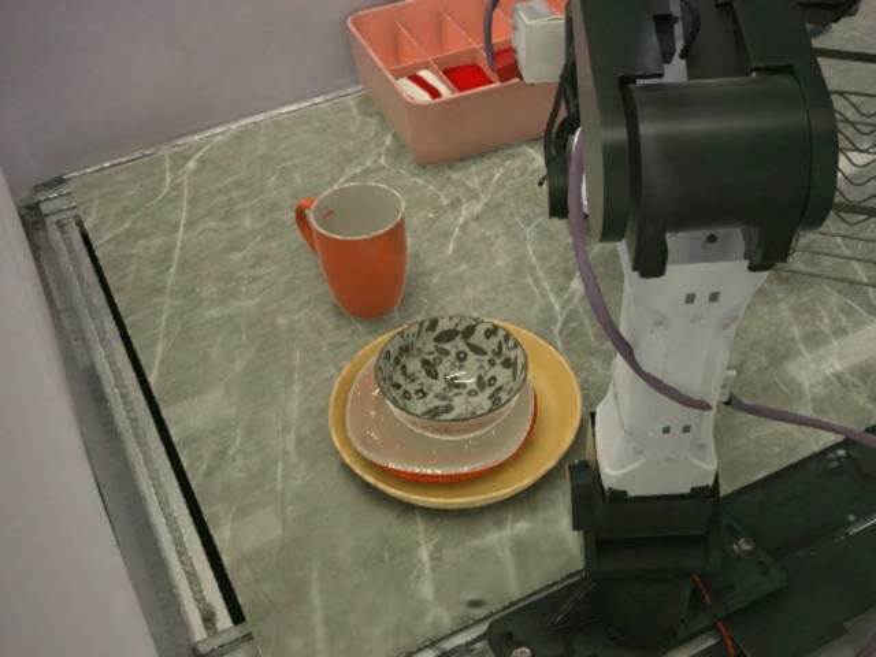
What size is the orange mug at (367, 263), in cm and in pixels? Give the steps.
Actual size ≈ 12.2 cm
Edge pixels: (340, 186), (386, 314)
Size in pixels = √((386 − 340)² + (314 − 186)²) = 136 px
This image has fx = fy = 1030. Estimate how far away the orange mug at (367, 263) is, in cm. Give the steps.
Distance from the camera = focal length × actual size / size in pixels = 1030 × 12.2 / 136 = 92.4 cm
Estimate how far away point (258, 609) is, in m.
0.720
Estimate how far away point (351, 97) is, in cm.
123.4
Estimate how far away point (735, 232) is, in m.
0.488
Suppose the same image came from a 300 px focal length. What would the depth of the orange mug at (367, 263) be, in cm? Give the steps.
Distance from the camera = focal length × actual size / size in pixels = 300 × 12.2 / 136 = 26.9 cm
